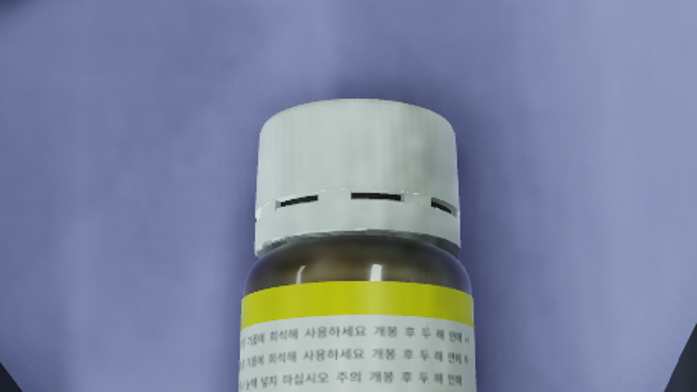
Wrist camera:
Could you estimate how far the point at x=671, y=181 is from the camera?
~11.1 cm
Identify whichever of the point at x=668, y=167 and the point at x=330, y=262 lies farther from the camera.
The point at x=668, y=167
Depth estimate for the point at x=84, y=385, please.
~10.9 cm
What distance separates the point at x=384, y=193 from the camera?
~9.1 cm
What's the depth of the point at x=113, y=79 in this frame?
~11.9 cm
Length of the straight line joining the point at x=384, y=193 and the point at x=671, y=181?
~4.1 cm
